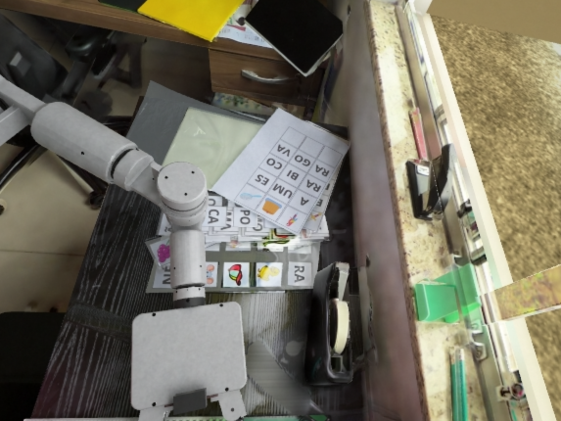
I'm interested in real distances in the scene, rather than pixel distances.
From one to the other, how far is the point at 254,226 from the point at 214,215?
0.271ft

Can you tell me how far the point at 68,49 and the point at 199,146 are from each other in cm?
58.6

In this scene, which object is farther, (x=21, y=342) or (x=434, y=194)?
(x=21, y=342)

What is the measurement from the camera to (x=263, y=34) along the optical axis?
965 millimetres

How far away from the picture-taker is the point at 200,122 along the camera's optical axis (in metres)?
0.795

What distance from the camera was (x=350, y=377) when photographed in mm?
469

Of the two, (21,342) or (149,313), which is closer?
(149,313)

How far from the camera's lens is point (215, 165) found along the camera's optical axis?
2.429 feet

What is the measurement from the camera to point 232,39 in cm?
96.4

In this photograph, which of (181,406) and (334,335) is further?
(334,335)

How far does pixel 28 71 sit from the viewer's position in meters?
1.099

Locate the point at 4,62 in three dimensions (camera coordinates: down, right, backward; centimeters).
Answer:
(-45.3, -84.0, -110.5)

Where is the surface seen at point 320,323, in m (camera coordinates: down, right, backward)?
(0.197, 0.072, -0.545)

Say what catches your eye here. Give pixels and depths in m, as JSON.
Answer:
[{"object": "white printed syllable sheet", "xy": [297, 171], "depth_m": 0.755}, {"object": "black tape dispenser", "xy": [318, 344], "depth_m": 0.528}, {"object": "laminated strip", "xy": [284, 262], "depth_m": 0.651}, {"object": "black notebook", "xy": [288, 2], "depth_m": 1.030}]

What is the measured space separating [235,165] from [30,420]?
0.537 m

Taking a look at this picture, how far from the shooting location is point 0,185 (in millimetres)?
1373

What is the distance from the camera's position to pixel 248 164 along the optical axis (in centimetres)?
74.6

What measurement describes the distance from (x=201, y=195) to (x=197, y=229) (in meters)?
0.108
